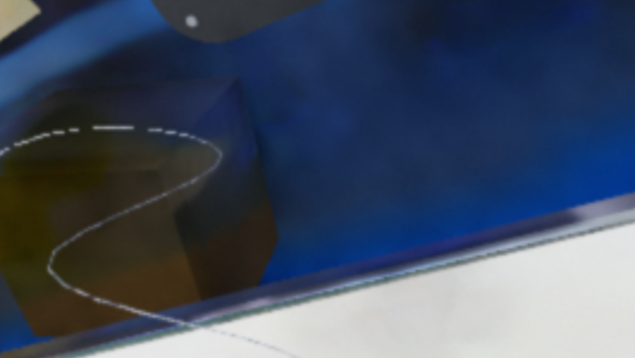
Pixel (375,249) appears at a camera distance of 122.7 centimetres.
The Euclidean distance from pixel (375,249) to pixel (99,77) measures 65.3 centimetres.
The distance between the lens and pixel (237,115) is 104.4 centimetres.
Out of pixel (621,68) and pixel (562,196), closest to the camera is pixel (621,68).
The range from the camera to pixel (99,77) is 115.5 centimetres.
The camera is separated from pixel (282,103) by 109.6 centimetres.
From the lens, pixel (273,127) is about 112.8 centimetres away.
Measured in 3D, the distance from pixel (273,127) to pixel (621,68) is 61.5 centimetres.
